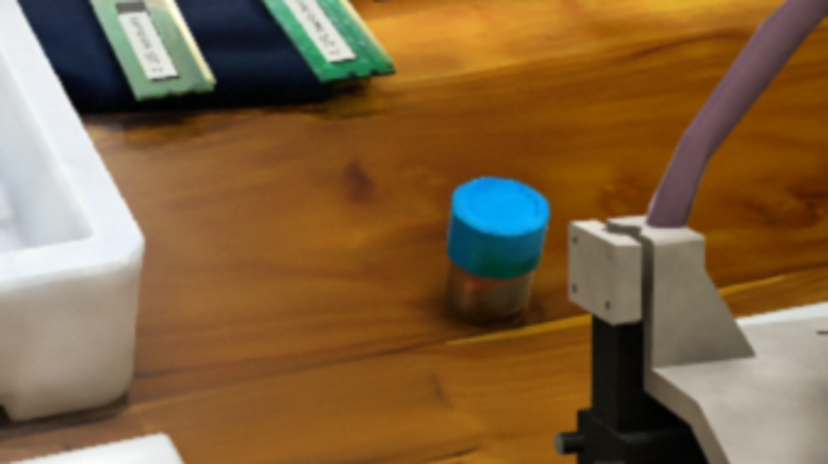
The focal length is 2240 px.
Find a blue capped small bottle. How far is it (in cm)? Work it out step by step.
Location: (502, 300)
Opposite edges: (445, 291), (528, 302)
Size in the image = √((528 - 445)² + (302 - 291)²) = 84 px
Real size ≈ 2.5 cm
Distance = focal length × real size / size in the image = 2240 × 2.5 / 84 = 66.7 cm
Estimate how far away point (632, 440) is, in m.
0.40
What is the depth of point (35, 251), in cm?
62.0
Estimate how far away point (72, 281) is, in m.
0.62
